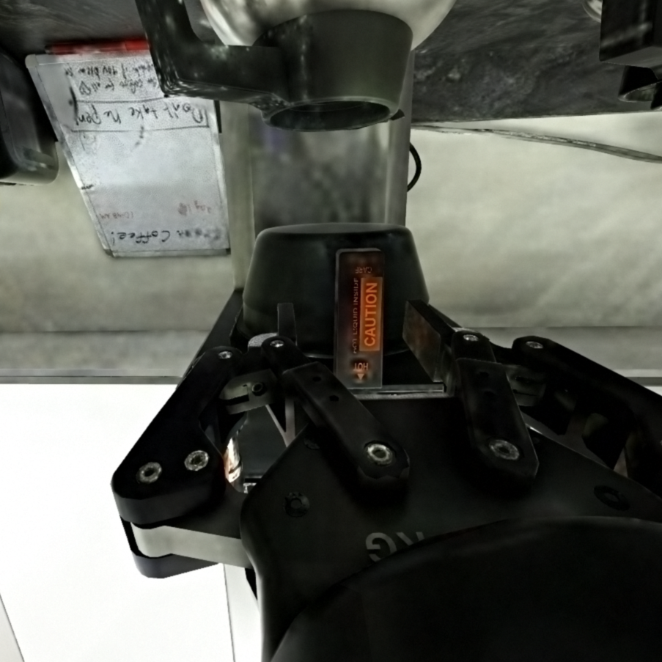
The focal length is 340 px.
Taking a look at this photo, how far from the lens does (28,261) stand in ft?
2.051

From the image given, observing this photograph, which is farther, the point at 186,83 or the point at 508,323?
the point at 508,323

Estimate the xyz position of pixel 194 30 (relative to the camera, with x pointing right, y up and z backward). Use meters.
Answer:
(-0.189, 0.414, -0.388)

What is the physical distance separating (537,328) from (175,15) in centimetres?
83.0

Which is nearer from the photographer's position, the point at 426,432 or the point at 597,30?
the point at 426,432

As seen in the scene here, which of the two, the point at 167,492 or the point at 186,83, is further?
the point at 186,83

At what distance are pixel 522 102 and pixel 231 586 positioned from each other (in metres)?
0.942

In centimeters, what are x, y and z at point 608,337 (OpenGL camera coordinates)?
(51.4, 0.1, -75.7)

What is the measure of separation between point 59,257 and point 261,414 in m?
0.727

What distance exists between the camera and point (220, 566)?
1.794 ft

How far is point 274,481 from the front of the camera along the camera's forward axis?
7.5cm

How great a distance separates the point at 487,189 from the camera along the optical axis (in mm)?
676

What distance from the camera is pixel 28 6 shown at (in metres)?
0.292

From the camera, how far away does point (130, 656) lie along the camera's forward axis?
61.7 cm

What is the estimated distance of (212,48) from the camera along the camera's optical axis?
0.138 m

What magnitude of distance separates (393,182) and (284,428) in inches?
13.28

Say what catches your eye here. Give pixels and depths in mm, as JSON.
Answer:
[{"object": "red marker", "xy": [133, 42], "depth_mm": 386}]

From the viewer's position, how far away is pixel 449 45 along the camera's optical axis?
1.741 feet
